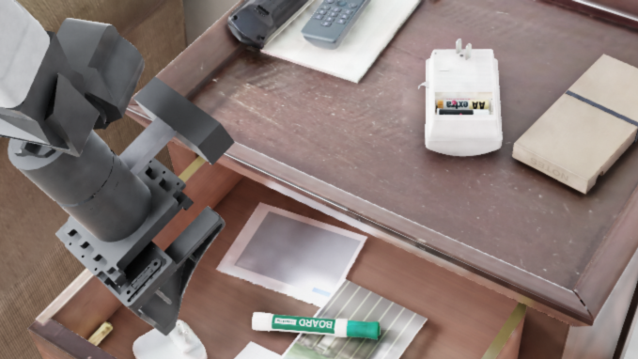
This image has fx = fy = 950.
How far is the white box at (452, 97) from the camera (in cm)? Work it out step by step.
Real span ≈ 7.3 cm
Edge pixels: (425, 99), (499, 95)
Span in pixels = √((499 - 425)² + (99 - 95)²) = 74 px
Distance from the camera = focal length × real span / span in pixels = 950 × 7.3 / 74 = 93.7 cm
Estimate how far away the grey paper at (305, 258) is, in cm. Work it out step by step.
Real span ≈ 12.8 cm
Edge pixels: (238, 234), (347, 273)
Span in pixels = √((347 - 238)² + (273 - 234)²) = 116 px
Distance from the camera = focal length × real span / span in pixels = 950 × 12.8 / 116 = 104.8 cm
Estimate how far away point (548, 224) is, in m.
0.85
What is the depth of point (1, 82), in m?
0.55
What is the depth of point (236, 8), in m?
1.02
